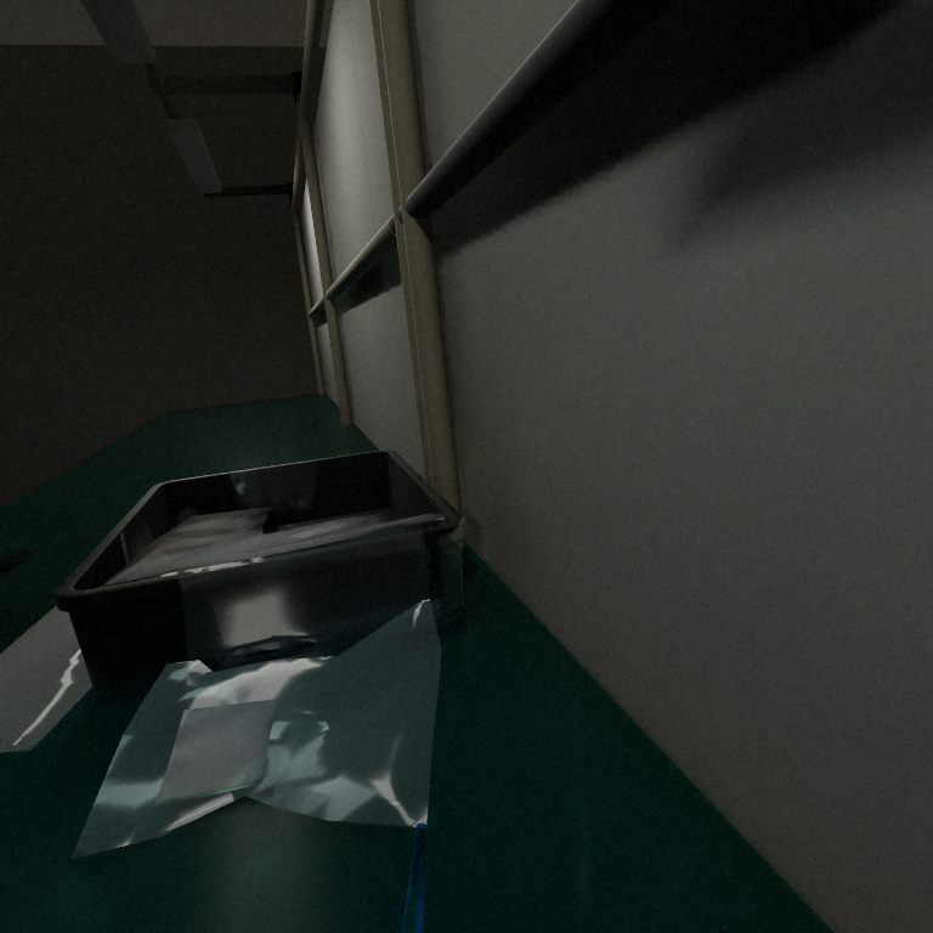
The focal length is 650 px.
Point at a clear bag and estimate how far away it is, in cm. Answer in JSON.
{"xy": [290, 717], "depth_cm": 37.9}
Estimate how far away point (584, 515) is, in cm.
40.5
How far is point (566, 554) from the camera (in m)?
0.44
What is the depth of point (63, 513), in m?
1.07
